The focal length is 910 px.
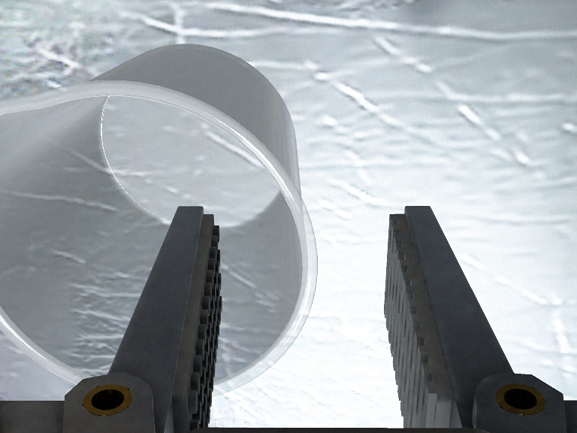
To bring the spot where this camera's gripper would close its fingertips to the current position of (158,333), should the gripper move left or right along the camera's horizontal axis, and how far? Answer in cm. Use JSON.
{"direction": "left", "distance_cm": 2.2}

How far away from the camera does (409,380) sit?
14.3 cm

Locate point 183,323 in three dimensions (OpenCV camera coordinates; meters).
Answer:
(-0.016, 0.016, 0.137)

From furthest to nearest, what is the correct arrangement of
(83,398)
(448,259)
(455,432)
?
(448,259) → (83,398) → (455,432)

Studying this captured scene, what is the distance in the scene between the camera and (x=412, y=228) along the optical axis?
16.2 cm

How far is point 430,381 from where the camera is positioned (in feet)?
0.42

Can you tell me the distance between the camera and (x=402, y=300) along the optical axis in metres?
0.15

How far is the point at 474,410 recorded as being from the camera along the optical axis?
4.47 inches

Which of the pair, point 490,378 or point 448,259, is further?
point 448,259

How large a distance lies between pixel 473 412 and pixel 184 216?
71mm

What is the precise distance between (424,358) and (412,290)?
1.7cm

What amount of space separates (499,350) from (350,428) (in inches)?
2.86

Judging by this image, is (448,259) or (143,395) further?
(448,259)

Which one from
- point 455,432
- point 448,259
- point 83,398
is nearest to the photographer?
point 455,432

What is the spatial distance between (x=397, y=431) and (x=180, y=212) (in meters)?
0.11

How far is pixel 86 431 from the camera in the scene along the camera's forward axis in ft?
0.35

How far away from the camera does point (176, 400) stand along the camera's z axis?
0.402 feet

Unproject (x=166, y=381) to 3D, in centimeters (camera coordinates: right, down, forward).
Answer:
(-1.6, 2.2, 12.3)

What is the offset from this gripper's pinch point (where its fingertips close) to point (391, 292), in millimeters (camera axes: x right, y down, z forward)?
(16, 4, -8)

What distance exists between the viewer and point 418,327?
138 mm

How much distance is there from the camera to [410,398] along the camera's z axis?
14.1cm

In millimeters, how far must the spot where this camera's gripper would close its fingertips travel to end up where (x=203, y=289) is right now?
29

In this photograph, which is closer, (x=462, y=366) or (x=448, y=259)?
(x=462, y=366)

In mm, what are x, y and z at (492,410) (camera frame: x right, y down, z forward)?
(25, 24, 111)
